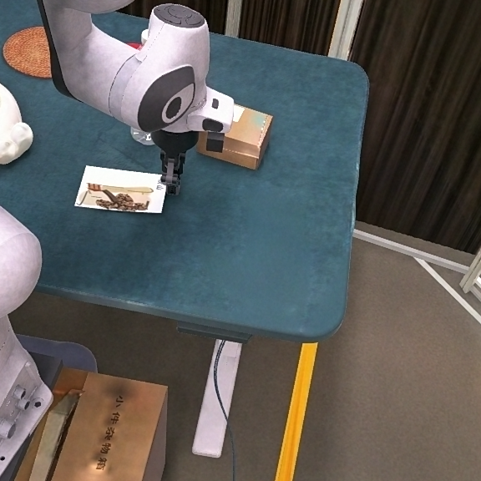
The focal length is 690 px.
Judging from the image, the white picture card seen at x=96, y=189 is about 141 mm long.
